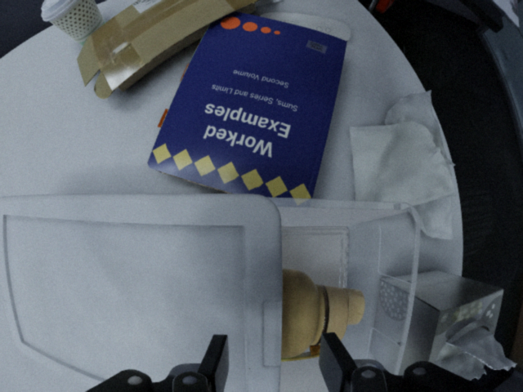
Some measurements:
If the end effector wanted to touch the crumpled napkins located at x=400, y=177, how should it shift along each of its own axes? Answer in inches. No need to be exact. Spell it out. Right: six inches, then up: four inches, then forward: six inches
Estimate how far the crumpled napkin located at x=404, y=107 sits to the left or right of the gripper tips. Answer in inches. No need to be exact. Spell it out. Right: seven inches
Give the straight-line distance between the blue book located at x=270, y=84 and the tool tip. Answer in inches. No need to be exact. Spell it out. Ten inches
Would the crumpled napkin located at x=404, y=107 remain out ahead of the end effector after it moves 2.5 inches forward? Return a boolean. True
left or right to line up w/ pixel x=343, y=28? Right
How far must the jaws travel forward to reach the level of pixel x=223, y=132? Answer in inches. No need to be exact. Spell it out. Five inches
